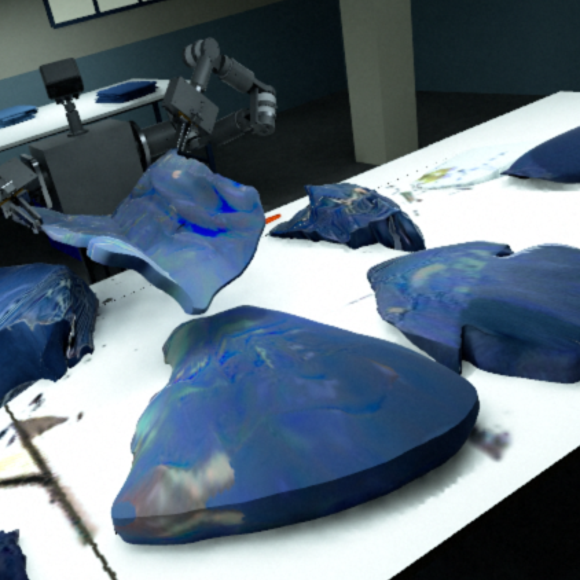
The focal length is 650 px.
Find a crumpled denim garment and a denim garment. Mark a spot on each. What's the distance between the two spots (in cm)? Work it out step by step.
Crumpled denim garment: pixel (337, 208), depth: about 177.4 cm
Denim garment: pixel (293, 432), depth: about 103.1 cm
Offset in the image plane: about 55.0 cm
Depth offset = 177.4 - 103.1 = 74.3 cm
Distance = sqrt(offset in the image plane^2 + depth offset^2) = sqrt(55.0^2 + 74.3^2) = 92.4 cm
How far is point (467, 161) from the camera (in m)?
2.003
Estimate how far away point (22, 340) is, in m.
1.437
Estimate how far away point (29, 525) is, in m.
1.064
